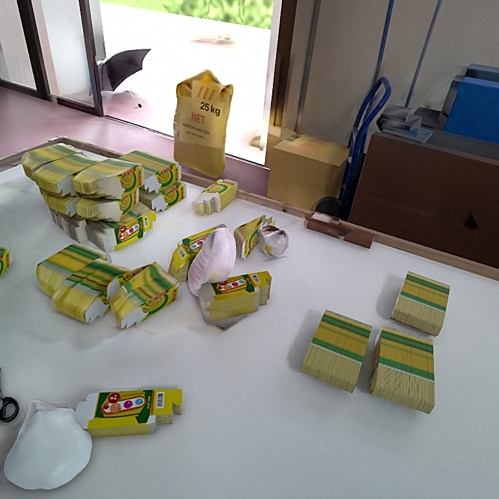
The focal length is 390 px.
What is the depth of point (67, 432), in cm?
66.4
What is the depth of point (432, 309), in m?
0.950
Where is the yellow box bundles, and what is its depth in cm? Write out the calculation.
Location: (106, 271)
Opposite edges: (62, 313), (110, 263)
Size in the image = √((110 - 62)² + (313 - 263)²) = 69 px
True size ≈ 16.8 cm
Distance from the camera = focal length · true size / size in the image = 390 · 16.8 / 69 = 95.0 cm
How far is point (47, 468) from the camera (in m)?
0.624
